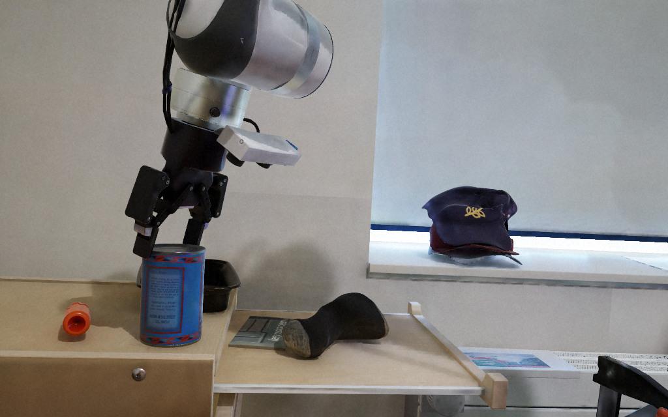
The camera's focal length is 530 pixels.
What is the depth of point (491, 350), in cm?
107.2
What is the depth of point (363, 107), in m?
1.049
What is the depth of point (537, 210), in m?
1.467
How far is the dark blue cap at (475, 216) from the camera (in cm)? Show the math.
Actual span ≈ 17.8 cm
Edge pixels: (427, 211), (508, 221)
Span in pixels = √((508 − 427)² + (221 − 211)²) = 82 px
Distance from the camera = focal length × actual span ÷ span in pixels = 530 × 17.8 ÷ 82 = 115.0 cm
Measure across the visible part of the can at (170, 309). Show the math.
Actual span ≈ 13.3 cm
Edge pixels: (169, 347), (174, 243)
Span in pixels = √((174 − 169)² + (347 − 243)²) = 104 px
